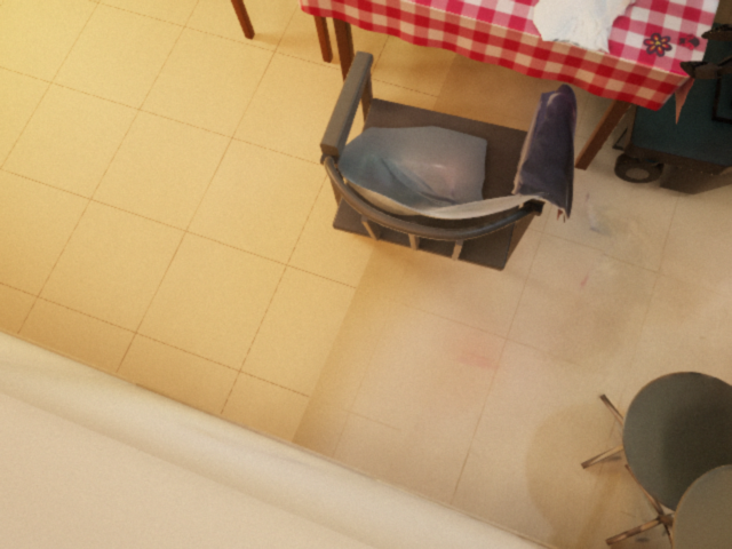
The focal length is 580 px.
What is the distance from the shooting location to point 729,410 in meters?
1.60

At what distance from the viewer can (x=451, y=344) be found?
86.50 inches

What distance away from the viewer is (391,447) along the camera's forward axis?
211.2 cm

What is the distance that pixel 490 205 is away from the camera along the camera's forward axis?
5.012ft

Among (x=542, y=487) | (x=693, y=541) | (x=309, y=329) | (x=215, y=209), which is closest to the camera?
(x=693, y=541)

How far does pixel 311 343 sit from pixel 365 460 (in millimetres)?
473

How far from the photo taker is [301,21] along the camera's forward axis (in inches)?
103.27

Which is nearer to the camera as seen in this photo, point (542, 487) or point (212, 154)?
point (542, 487)

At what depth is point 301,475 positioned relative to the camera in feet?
4.67

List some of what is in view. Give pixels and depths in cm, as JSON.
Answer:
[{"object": "blue-grey cloth", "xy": [446, 188], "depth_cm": 185.4}, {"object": "navy garment", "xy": [541, 169], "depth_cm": 159.9}]

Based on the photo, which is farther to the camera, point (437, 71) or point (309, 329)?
point (437, 71)

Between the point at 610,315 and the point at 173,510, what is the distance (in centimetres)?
189.1

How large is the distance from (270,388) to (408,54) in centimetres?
153.3

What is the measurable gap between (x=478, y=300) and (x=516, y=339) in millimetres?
201

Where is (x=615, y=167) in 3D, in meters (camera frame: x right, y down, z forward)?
(0.959, -0.410, 2.236)

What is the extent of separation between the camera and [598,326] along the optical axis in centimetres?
218.1

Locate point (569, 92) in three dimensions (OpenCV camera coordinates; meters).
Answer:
(0.596, -0.536, 1.711)

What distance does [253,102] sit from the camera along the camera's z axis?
2528 mm
